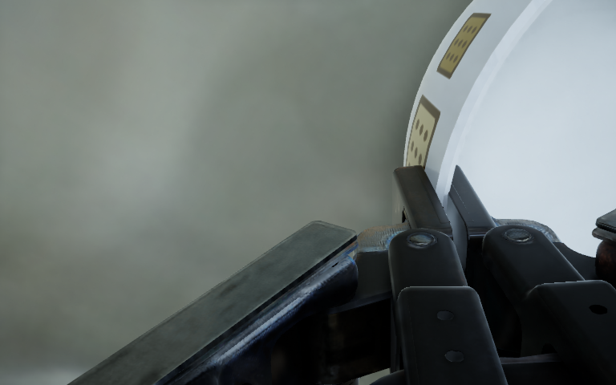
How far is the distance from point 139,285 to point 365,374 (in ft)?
0.43

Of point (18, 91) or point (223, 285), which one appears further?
point (18, 91)

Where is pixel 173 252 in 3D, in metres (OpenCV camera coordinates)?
(-0.045, 0.020, 0.235)

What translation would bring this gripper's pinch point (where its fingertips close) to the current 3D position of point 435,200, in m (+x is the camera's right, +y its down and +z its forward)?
(-0.002, -0.001, -0.026)

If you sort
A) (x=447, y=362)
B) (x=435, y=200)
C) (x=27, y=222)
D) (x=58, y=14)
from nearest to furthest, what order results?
(x=447, y=362), (x=435, y=200), (x=58, y=14), (x=27, y=222)

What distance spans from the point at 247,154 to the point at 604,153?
0.12 meters

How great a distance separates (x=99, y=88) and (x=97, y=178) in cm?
2.9

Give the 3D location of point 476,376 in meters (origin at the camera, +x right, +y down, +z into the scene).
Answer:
(0.020, 0.022, 0.084)

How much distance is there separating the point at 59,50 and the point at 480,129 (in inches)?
4.98

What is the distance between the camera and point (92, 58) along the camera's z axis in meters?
0.21

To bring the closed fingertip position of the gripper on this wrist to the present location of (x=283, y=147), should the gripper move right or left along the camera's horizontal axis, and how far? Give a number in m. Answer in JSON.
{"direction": "left", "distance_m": 0.036}

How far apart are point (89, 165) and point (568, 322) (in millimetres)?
163

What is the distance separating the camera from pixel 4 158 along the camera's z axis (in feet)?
0.69

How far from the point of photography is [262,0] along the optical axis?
210mm

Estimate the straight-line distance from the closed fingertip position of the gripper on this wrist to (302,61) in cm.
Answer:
7.2

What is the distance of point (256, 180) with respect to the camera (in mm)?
232

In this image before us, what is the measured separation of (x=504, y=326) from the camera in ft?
0.42

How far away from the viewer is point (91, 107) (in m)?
0.21

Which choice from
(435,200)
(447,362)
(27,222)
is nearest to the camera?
(447,362)

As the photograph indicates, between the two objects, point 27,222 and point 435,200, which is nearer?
point 435,200

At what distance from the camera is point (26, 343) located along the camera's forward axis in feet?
0.78

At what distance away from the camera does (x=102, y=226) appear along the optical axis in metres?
0.23

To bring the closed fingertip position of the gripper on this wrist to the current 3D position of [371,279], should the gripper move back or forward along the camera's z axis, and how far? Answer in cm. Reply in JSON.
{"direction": "back", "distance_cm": 4.7}

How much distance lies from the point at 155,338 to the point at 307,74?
5.52 inches

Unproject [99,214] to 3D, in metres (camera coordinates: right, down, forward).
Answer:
(-0.067, 0.007, 0.225)

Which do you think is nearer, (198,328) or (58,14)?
(198,328)

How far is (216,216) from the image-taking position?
0.766ft
